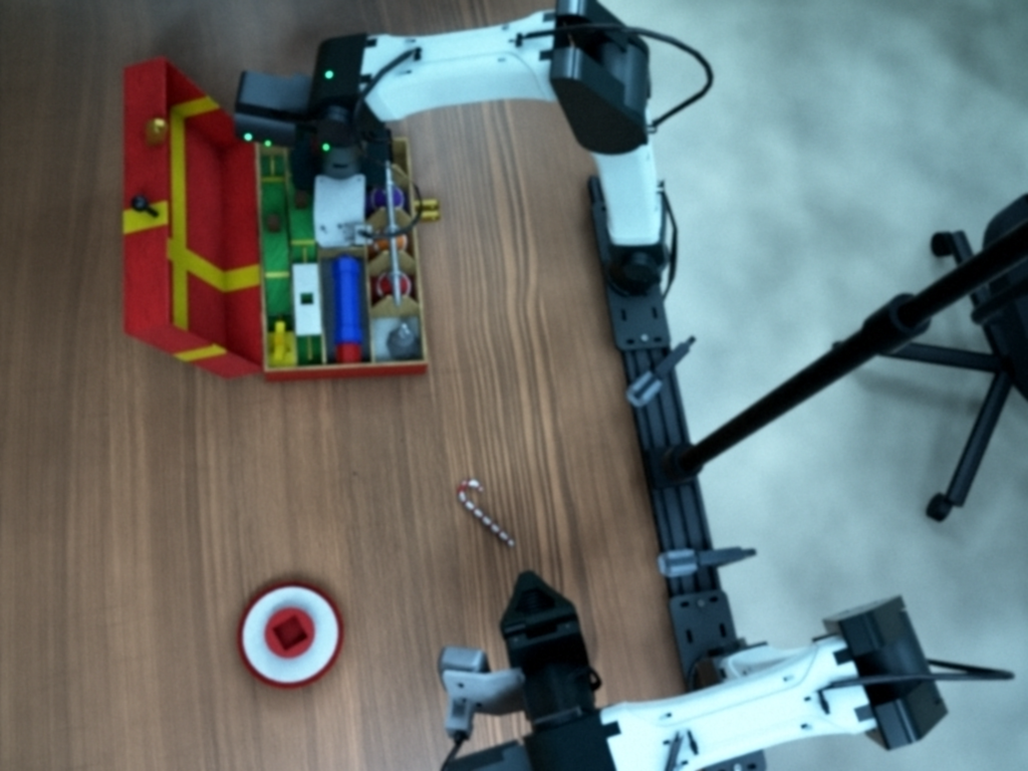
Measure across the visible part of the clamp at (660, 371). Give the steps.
True size ≈ 11.4 cm
Opposite edges: (630, 402), (695, 337)
Size in pixels = sqrt((695 - 630)^2 + (402 - 337)^2) = 92 px
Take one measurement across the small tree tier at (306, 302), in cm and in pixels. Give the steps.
True size ≈ 13.7 cm
Opposite edges: (303, 245), (310, 359)
Size in pixels = sqrt((310 - 303)^2 + (359 - 245)^2) = 114 px
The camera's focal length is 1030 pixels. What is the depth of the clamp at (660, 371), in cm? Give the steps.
Depth = focal length * true size / size in pixels = 1030 * 11.4 / 92 = 127.6 cm
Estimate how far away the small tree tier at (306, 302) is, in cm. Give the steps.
Depth = focal length * true size / size in pixels = 1030 * 13.7 / 114 = 123.8 cm
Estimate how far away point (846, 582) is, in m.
2.016
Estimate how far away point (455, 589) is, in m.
1.152
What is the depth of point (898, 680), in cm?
69.6
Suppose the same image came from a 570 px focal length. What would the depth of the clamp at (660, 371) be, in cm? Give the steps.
Depth = focal length * true size / size in pixels = 570 * 11.4 / 92 = 70.6 cm
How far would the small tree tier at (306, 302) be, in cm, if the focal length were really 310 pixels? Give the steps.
Depth = focal length * true size / size in pixels = 310 * 13.7 / 114 = 37.3 cm
